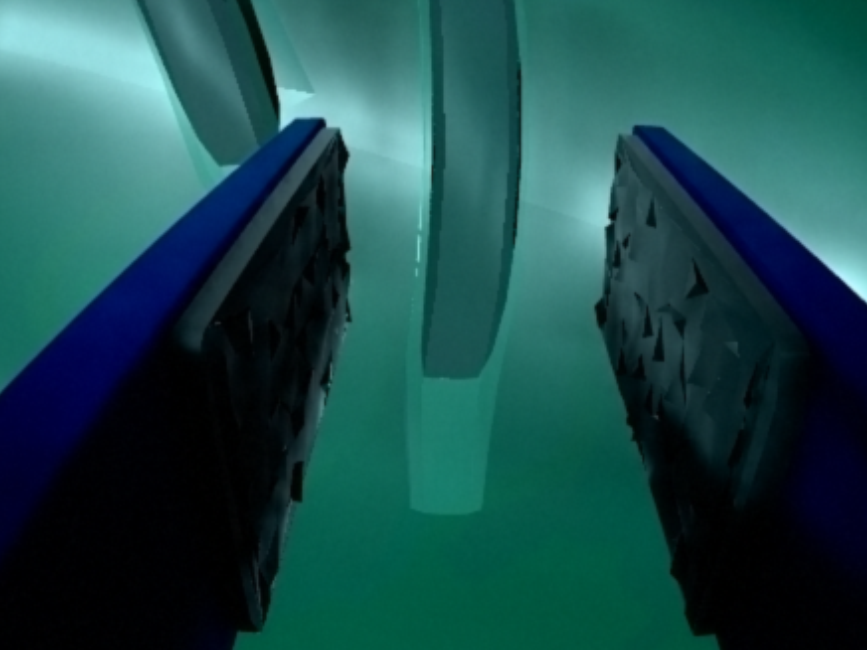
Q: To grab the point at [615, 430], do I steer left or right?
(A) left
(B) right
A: (B)
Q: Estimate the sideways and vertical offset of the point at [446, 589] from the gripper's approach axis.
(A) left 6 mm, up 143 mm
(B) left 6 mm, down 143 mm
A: (B)
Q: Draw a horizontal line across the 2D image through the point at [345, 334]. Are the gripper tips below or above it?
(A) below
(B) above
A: (B)
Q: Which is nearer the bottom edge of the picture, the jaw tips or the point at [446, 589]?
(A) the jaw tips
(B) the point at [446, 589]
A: (B)
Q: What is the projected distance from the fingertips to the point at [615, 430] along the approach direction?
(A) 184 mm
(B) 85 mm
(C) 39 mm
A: (B)
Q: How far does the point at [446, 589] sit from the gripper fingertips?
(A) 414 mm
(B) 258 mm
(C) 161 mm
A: (C)
